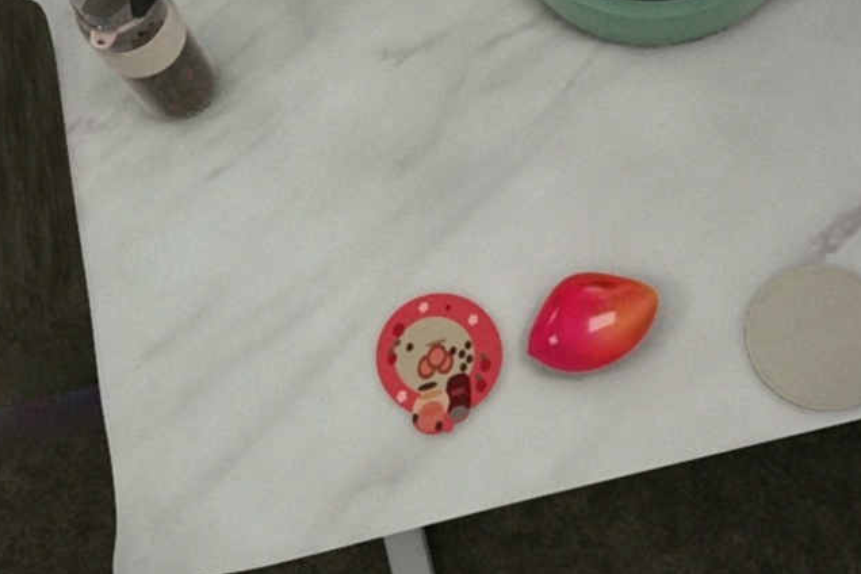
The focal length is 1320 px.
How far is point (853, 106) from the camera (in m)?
1.156
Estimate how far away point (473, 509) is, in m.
1.097
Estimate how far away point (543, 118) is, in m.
1.211
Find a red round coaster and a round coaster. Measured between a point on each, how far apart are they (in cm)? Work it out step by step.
Red round coaster: pixel (424, 336), depth ≈ 115.5 cm
Round coaster: pixel (845, 317), depth ≈ 108.9 cm
Gap in the image plane ≈ 34.5 cm
Depth gap = 115.5 - 108.9 = 6.6 cm
Total distance = √(gap in the image plane² + depth gap²) = √(34.5² + 6.6²) = 35.1 cm
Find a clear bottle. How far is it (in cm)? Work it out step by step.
Location: (180, 64)
Edge pixels: (107, 65), (177, 5)
Apparent size = √((177 - 107)² + (65 - 5)²) = 92 px
Physical size ≈ 8.3 cm
Depth = focal length · physical size / apparent size = 1320 · 8.3 / 92 = 119.1 cm
